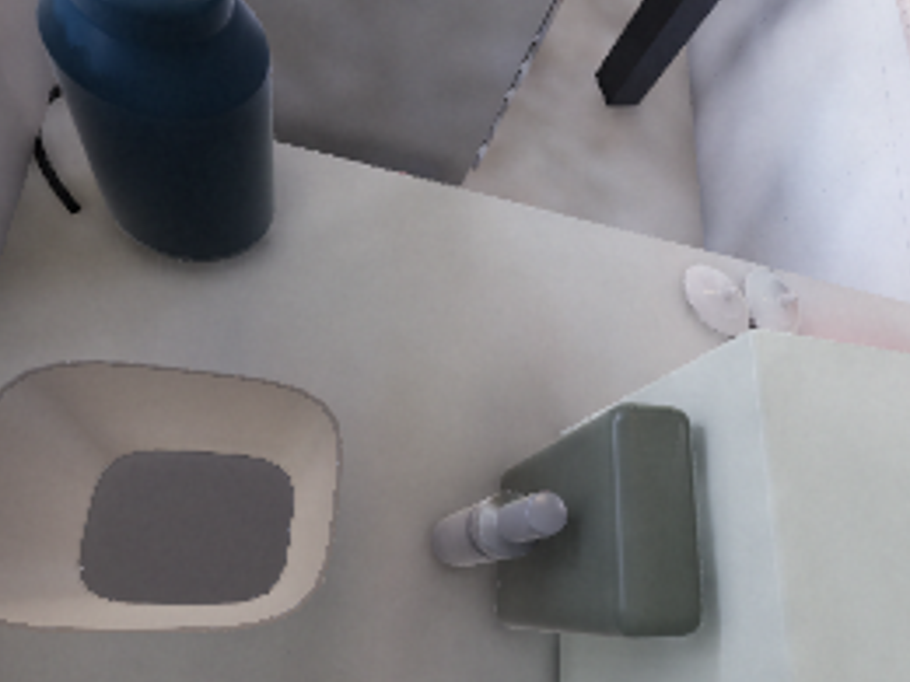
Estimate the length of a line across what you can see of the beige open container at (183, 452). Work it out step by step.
Physical size ~ 14.9 cm
Edge pixels: (141, 364), (141, 632)
Size in the image = 632 - 364 = 268 px
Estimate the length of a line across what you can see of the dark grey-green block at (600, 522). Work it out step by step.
Physical size ~ 14.9 cm
Edge pixels: (600, 413), (600, 636)
Size in the image = 636 - 413 = 223 px
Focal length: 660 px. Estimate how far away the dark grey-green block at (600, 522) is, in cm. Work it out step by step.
Depth = focal length * physical size / size in the image = 660 * 14.9 / 223 = 44.1 cm
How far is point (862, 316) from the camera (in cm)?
98.4
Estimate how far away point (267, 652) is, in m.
0.565
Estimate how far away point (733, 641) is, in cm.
41.9
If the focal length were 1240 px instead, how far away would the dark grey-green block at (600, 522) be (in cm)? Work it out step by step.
Depth = focal length * physical size / size in the image = 1240 * 14.9 / 223 = 82.9 cm
